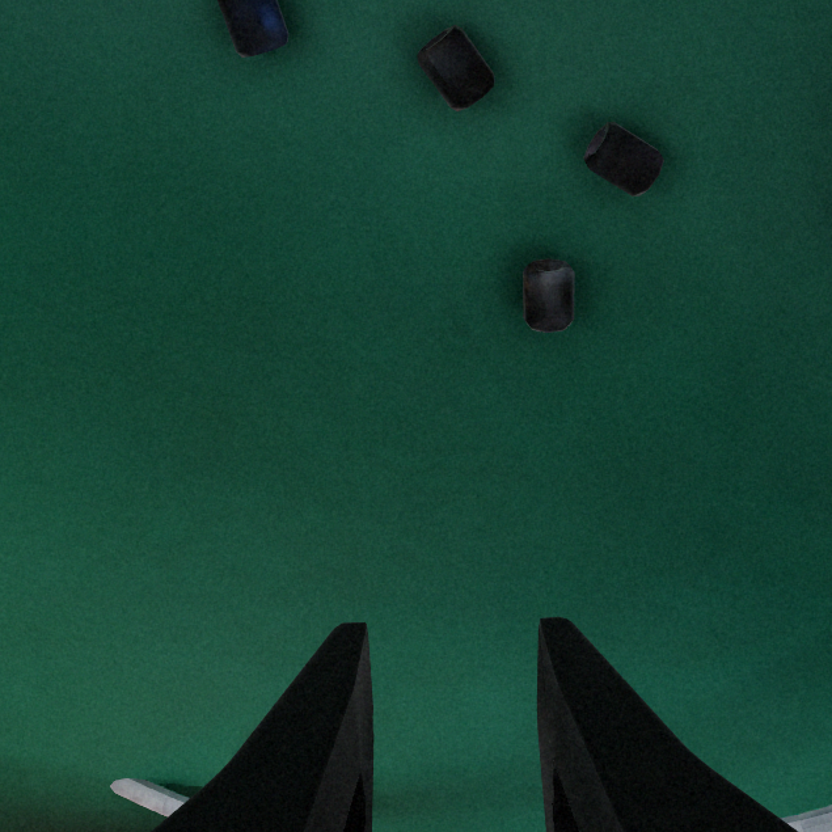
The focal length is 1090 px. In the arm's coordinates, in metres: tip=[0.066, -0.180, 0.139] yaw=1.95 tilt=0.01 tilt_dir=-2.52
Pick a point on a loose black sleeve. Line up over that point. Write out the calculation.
Loose black sleeve: at (553, 299)
Going straight down, the gripper lands at: (446, 400)
Error right in the picture ≈ 0.015 m
Error up in the picture ≈ 0.020 m
Picture right, in the arm's axes = (cos(yaw), sin(yaw)) = (cos(1.95), sin(1.95)) = (-0.370, 0.929)
Picture up, in the arm's axes = (-sin(yaw), cos(yaw)) = (-0.929, -0.370)
Move = error right × picture right + error up × picture up = 0.015 × (-0.370, 0.929) + 0.020 × (-0.929, -0.370) = (-0.024, 0.007) m
Goal = tip + move = (0.066, -0.180) + (-0.024, 0.007) = (0.042, -0.173) m
Length of the move = √((-0.024)² + 0.007²) = 0.025 m
Lined up to begin with (within 0.02 m)? 0.025 ≥ 0.02, so no
